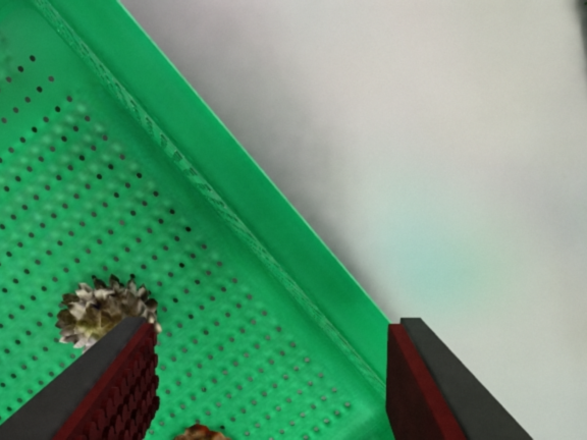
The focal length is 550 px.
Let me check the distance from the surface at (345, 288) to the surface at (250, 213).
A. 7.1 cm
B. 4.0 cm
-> B
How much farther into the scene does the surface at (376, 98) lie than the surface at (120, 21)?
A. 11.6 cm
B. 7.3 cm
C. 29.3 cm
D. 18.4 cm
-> A
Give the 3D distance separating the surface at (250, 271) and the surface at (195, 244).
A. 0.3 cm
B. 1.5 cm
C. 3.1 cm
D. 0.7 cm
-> C
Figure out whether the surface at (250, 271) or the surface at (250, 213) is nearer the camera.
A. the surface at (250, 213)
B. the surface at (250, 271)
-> A
